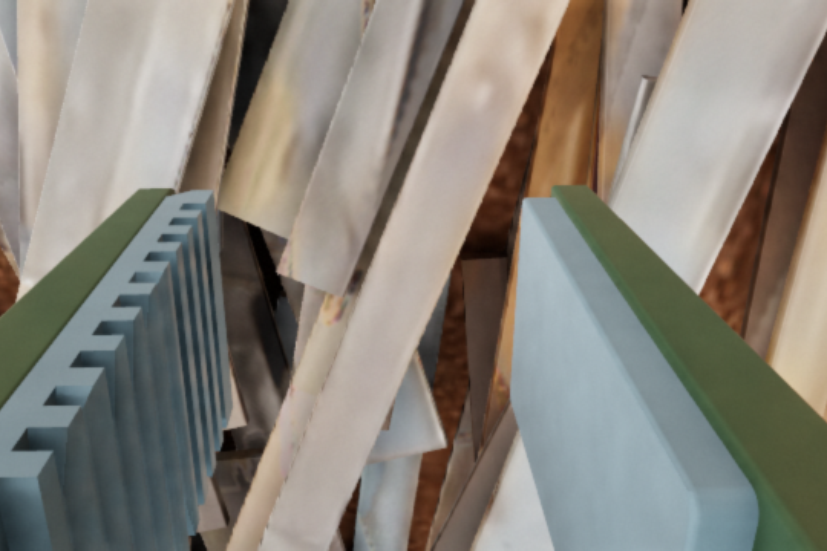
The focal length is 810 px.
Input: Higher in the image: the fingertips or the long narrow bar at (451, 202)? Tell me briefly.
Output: The long narrow bar at (451, 202) is higher in the image.
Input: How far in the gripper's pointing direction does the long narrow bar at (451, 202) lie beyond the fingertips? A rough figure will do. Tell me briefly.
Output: The long narrow bar at (451, 202) is 12 centimeters ahead.
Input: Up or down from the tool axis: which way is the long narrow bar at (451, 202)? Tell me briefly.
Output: You'd move down.
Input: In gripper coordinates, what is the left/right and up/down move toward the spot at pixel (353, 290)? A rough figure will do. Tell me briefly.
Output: Shift 1 centimeter to the left and 6 centimeters down.
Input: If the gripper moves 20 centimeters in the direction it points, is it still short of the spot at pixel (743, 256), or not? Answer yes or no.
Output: No.
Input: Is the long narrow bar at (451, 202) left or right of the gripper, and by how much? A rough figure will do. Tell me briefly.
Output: Approximately 2 centimeters to the right.
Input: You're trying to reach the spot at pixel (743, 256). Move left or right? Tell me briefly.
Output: The answer is right.
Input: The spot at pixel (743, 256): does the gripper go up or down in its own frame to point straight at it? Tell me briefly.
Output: It's down in the gripper's frame.
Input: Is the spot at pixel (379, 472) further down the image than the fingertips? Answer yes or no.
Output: Yes.
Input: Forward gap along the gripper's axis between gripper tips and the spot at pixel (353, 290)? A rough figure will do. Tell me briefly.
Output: Close to 13 centimeters.
